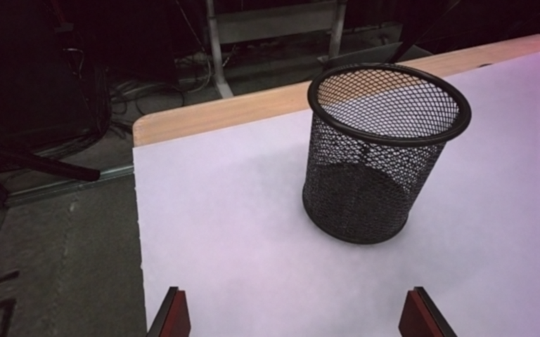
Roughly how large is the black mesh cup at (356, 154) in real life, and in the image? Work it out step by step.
Real span ≈ 12.9 cm
Opposite edges: (313, 223), (412, 68)
Span in the image = sqrt((412 - 313)^2 + (223 - 68)^2) = 184 px
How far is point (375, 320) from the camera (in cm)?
17.0
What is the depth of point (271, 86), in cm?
168.2
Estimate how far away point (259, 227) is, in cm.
21.8
